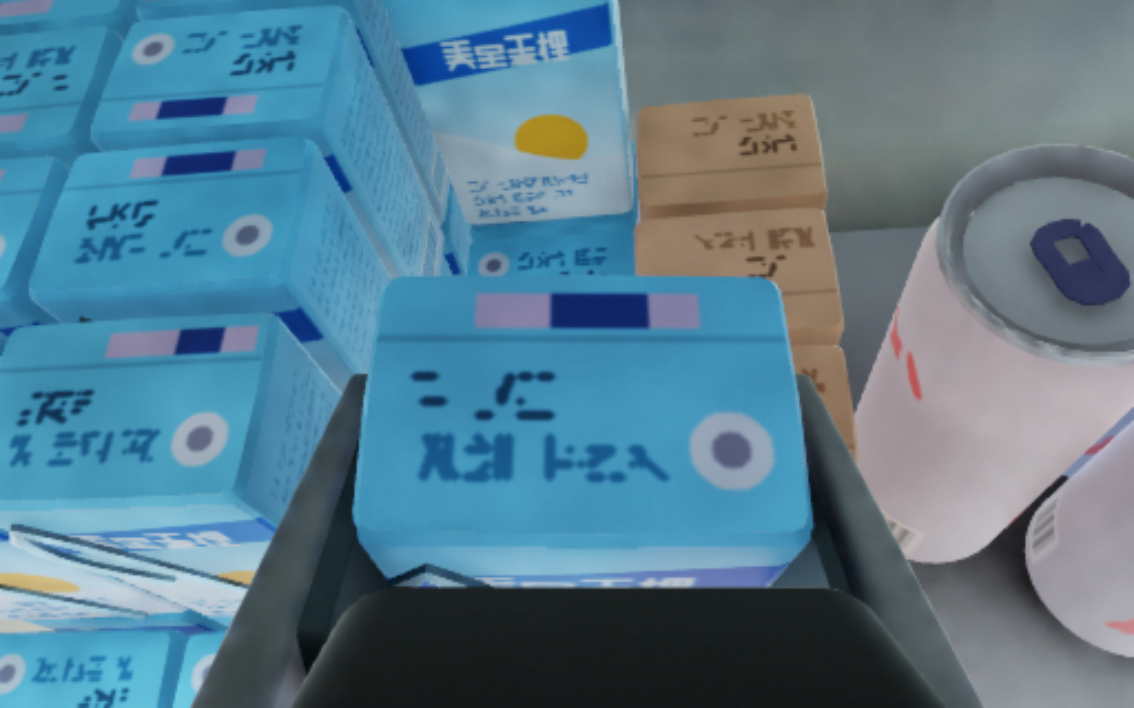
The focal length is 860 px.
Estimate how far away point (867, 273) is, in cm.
33.5
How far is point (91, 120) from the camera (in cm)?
18.3
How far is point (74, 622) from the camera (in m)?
0.226
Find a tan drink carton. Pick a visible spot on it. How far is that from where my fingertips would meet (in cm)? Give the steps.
Where the fingertips would meet: pixel (579, 439), depth ≈ 12.3 cm
Tan drink carton: pixel (696, 173), depth ≈ 23.5 cm
Forward = object depth − fingertip depth = 23.5 − 12.3 = 11.2 cm
Right of the fingertips ≈ 3.4 cm
Down from the fingertips ≈ -6.2 cm
Distance = √(forward² + right² + down²) = √(11.2² + 3.4² + (-6.2)²) = 13.2 cm
